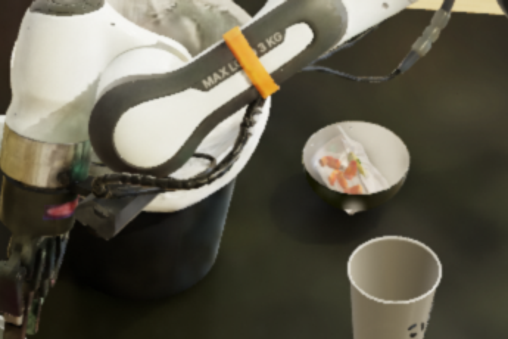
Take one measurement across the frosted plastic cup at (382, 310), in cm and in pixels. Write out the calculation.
Actual size ~ 8.3 cm
Opposite edges: (352, 313), (431, 307)
Size in pixels = sqrt((431 - 352)**2 + (313 - 307)**2) = 79 px
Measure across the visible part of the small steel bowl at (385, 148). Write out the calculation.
Actual size ~ 12.0 cm
Opposite edges: (303, 165), (409, 165)
Size in pixels = 409 - 303 = 106 px
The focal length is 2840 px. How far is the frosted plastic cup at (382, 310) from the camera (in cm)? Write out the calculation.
Distance = focal length * actual size / size in pixels = 2840 * 8.3 / 79 = 298.4 cm
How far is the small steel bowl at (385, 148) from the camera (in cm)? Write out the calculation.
Distance = focal length * actual size / size in pixels = 2840 * 12.0 / 106 = 321.5 cm
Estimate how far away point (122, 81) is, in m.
2.603
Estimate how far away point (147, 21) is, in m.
3.127
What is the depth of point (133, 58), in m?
2.657
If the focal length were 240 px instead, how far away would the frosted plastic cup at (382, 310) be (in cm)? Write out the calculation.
Distance = focal length * actual size / size in pixels = 240 * 8.3 / 79 = 25.2 cm
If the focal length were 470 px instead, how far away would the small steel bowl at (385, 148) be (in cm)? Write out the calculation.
Distance = focal length * actual size / size in pixels = 470 * 12.0 / 106 = 53.2 cm
